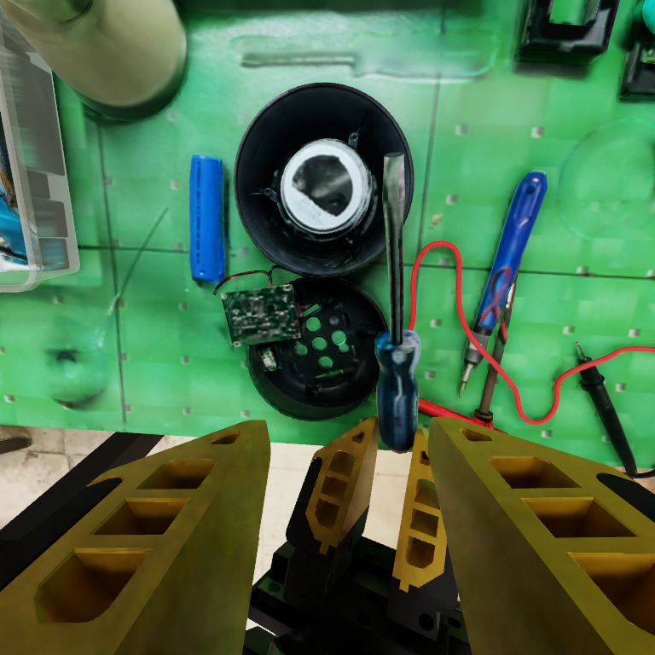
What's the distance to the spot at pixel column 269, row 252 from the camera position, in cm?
19.4
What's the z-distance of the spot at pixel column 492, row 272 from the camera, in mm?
224
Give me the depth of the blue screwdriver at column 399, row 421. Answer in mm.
160
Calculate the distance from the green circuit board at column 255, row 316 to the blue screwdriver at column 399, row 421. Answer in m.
0.114
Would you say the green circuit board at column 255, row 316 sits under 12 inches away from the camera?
yes
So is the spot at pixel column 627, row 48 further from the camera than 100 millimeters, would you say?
yes
